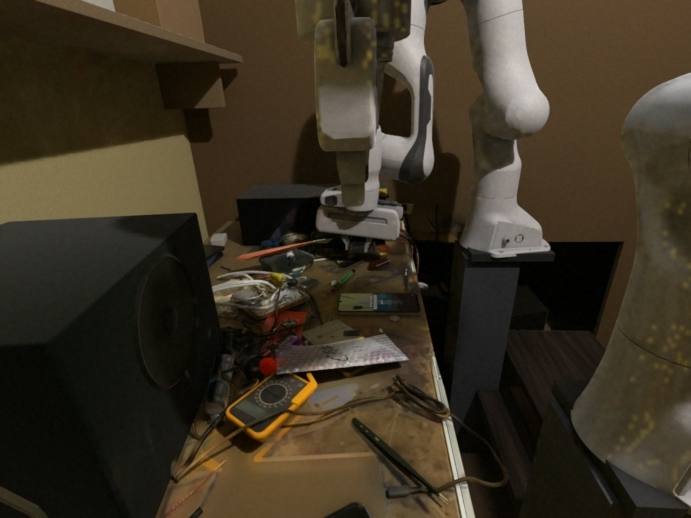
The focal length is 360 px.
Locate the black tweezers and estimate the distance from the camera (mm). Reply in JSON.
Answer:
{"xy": [412, 472], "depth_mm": 389}

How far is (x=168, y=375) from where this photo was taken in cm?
40.5

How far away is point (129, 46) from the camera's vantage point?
72.6 cm

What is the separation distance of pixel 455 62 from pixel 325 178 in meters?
0.524

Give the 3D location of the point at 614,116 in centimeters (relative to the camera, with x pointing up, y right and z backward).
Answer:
(43.1, 81.4, -108.5)

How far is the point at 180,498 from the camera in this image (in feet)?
1.252

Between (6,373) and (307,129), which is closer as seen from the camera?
(6,373)

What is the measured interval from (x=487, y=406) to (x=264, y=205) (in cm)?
86.3

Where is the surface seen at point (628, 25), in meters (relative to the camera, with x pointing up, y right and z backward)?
(0.648, 0.784, -0.992)

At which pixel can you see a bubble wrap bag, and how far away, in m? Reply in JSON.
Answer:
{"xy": [292, 359], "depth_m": 0.517}

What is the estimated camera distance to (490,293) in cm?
96.5

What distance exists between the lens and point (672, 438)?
0.340 m

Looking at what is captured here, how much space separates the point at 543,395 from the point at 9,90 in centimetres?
129.1

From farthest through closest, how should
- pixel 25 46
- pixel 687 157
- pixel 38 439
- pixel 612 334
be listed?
pixel 25 46
pixel 612 334
pixel 687 157
pixel 38 439

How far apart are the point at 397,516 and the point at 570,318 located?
6.396 ft

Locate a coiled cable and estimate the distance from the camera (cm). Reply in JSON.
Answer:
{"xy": [421, 396], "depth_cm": 47.8}

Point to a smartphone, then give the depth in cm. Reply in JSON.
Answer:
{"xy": [390, 301], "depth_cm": 72.4}

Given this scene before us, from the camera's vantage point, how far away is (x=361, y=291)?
78.6 cm

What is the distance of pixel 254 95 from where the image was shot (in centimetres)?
113.1

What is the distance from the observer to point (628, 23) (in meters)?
0.990

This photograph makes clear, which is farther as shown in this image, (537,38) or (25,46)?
(537,38)
